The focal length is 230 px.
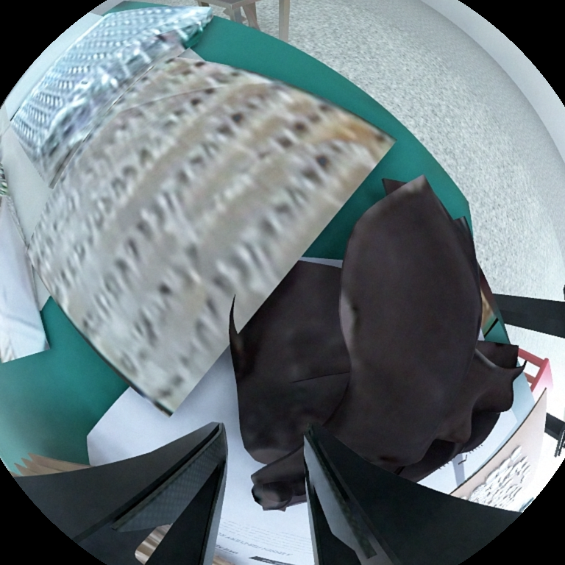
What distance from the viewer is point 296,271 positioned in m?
0.10

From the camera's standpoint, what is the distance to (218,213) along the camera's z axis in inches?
3.93

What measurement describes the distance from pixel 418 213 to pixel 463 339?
53 millimetres

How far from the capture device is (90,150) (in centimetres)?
9.7

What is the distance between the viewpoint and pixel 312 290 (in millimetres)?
105

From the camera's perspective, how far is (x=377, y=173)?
113 millimetres

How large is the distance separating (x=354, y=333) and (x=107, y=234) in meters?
0.13

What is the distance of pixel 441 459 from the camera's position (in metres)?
0.10

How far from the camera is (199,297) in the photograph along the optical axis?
0.332 ft

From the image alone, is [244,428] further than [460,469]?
No

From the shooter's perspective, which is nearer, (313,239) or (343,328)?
(343,328)

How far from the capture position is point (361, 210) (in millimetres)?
114

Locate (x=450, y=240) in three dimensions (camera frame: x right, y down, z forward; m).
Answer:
(0.072, -0.018, 0.078)

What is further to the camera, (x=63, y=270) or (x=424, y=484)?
(x=424, y=484)

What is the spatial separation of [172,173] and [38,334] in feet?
0.55

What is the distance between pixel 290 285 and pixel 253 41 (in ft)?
0.63

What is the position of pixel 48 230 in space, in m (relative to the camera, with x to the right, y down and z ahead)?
(-0.166, -0.037, 0.098)
